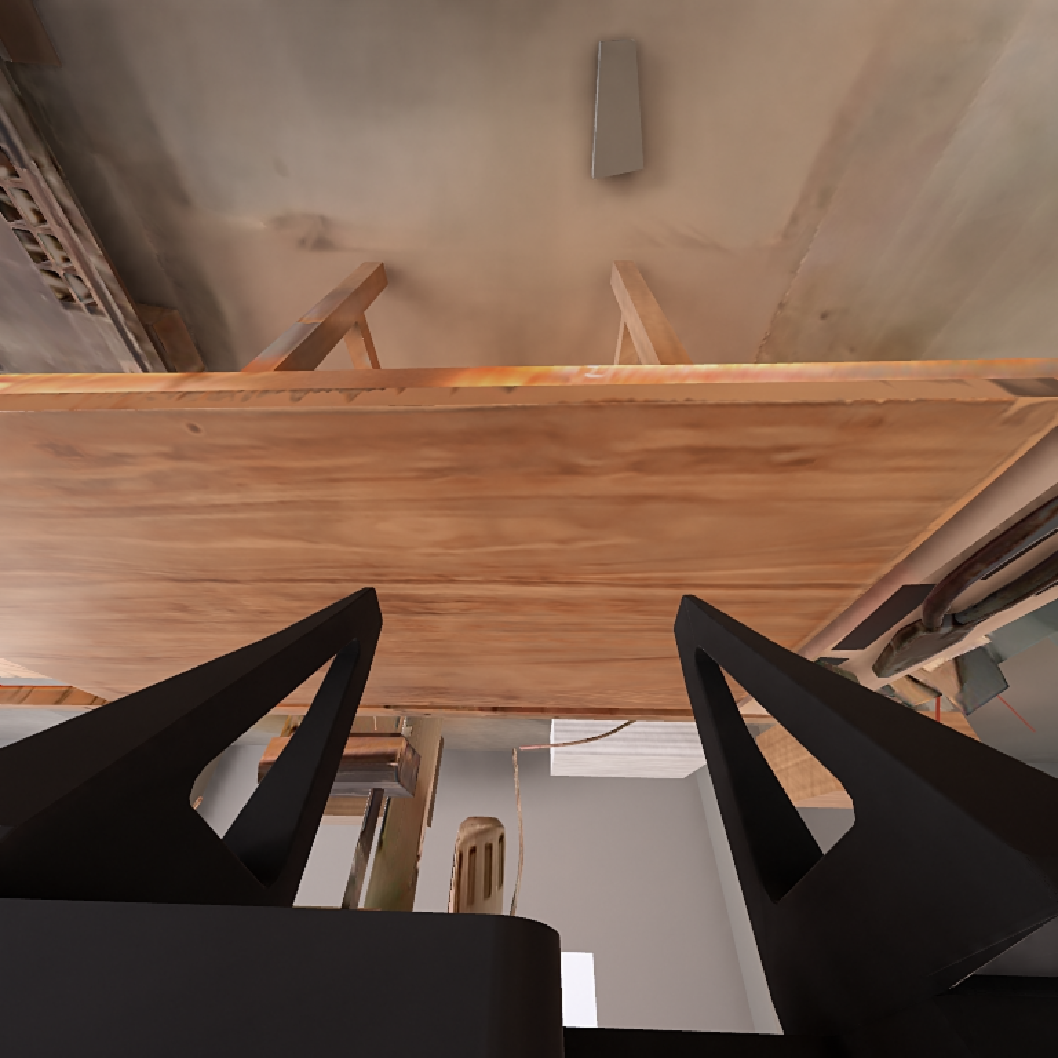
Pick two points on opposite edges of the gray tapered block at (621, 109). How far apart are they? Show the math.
Real size ~ 7.2 cm
Edges: (595, 109), (640, 109)
Apparent size = 640 - 595 = 45 px
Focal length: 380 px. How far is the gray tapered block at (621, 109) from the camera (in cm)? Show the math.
Distance = focal length * real size / apparent size = 380 * 7.2 / 45 = 60.8 cm
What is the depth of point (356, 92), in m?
0.626
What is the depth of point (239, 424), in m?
0.144
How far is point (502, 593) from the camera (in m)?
0.227
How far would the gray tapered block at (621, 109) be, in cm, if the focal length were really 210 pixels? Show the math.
Distance = focal length * real size / apparent size = 210 * 7.2 / 45 = 33.6 cm
